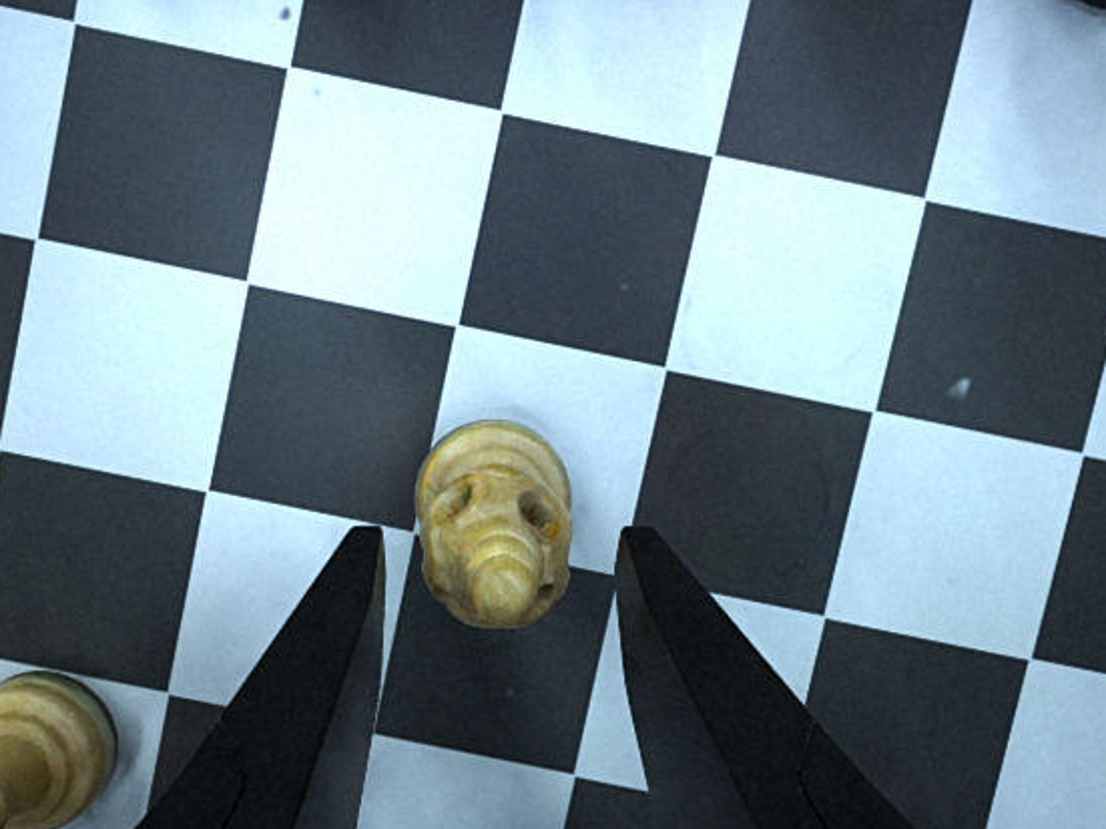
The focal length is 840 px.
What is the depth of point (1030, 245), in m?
0.154
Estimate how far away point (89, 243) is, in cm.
15.5
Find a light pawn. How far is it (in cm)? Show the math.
Pixel: (488, 528)
Edge pixels: (419, 523), (571, 523)
Size in pixels = 571 - 419 = 152 px
Real size ≈ 2.0 cm
Distance from the camera = focal length · real size / size in pixels = 840 · 2.0 / 152 = 11.1 cm
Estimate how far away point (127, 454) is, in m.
0.158
